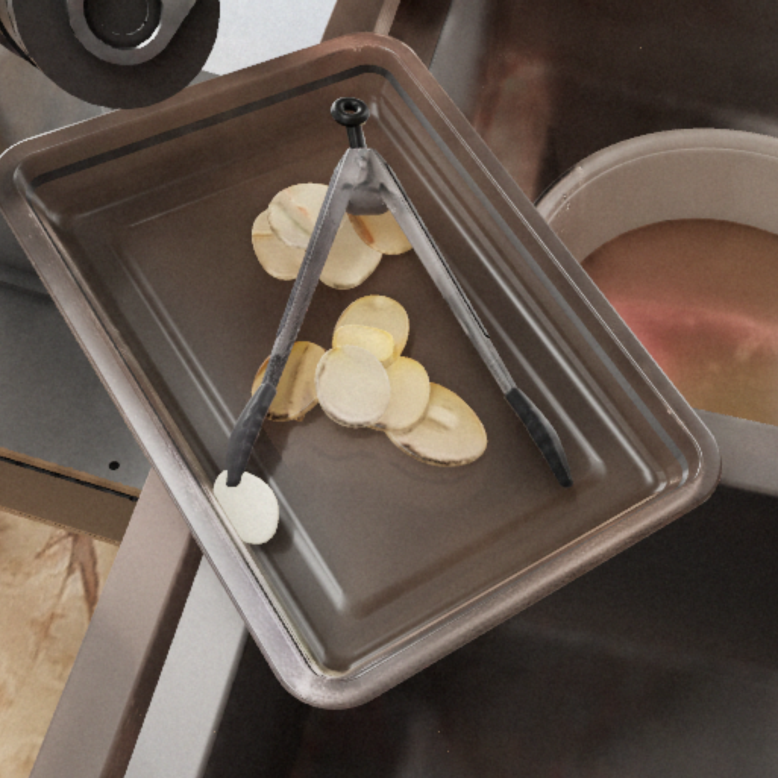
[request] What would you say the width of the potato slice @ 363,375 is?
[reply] 0.038 meters
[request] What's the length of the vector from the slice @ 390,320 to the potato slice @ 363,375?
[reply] 0.041 meters
